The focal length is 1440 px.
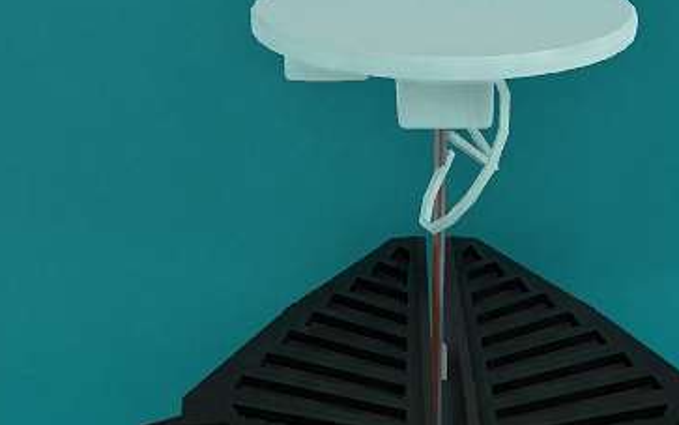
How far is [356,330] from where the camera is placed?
0.161m

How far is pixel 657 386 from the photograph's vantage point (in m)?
0.150

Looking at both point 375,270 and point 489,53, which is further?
point 375,270

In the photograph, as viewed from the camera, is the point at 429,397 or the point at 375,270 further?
the point at 375,270

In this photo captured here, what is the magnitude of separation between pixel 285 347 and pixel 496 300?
0.026 m

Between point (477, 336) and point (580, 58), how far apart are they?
0.034 metres

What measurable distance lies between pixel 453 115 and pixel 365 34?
0.014 m

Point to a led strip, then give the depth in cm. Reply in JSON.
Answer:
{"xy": [462, 51], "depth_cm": 14.0}

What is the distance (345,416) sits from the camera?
0.144 m

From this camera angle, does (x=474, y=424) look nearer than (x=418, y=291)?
Yes

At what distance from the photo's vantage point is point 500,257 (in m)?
0.174

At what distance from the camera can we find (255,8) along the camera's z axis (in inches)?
6.13

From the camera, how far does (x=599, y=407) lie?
14.5cm

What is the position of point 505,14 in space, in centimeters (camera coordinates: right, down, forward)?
(1.8, -2.1, 15.3)

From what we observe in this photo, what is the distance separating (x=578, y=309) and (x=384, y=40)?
0.041 meters

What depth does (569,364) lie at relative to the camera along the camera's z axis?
153 mm

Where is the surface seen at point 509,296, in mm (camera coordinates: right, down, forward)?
(20, 10, 168)

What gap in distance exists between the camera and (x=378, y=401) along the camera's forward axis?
0.481ft
